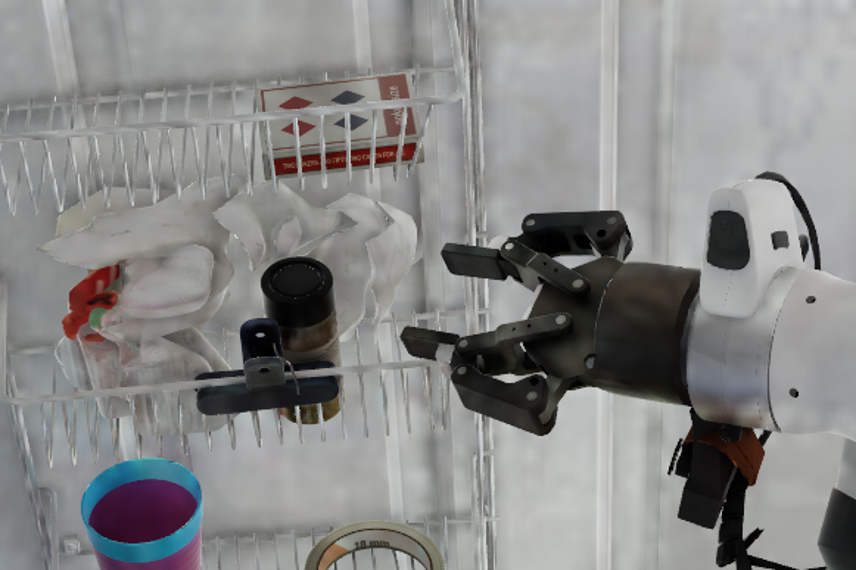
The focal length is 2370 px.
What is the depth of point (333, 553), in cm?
161.4
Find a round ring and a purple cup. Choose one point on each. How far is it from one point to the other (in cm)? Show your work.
Round ring: pixel (316, 564), depth: about 159.5 cm
Purple cup: pixel (139, 556), depth: about 150.6 cm
Offset across the image: about 11.5 cm
Depth offset = 159.5 - 150.6 = 8.9 cm
Straight-line distance = sqrt(offset across the image^2 + depth offset^2) = sqrt(11.5^2 + 8.9^2) = 14.5 cm
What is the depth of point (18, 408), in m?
1.526
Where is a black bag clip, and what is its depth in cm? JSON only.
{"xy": [243, 396], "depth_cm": 139.2}
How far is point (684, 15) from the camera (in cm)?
138.5
